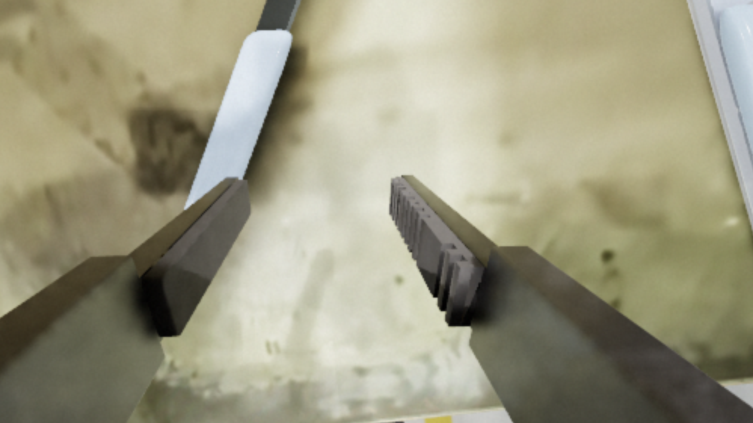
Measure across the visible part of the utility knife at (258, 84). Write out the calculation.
True size ≈ 2.4 cm
Edge pixels: (231, 75), (274, 90)
Apparent size = √((274 - 231)² + (90 - 75)²) = 46 px
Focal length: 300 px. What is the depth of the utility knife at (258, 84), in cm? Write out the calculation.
Distance = focal length · true size / apparent size = 300 · 2.4 / 46 = 15.7 cm
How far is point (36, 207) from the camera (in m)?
0.183
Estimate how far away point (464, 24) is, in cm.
16.6
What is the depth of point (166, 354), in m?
0.183
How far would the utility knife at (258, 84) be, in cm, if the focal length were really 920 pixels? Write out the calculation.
Distance = focal length · true size / apparent size = 920 · 2.4 / 46 = 48.0 cm
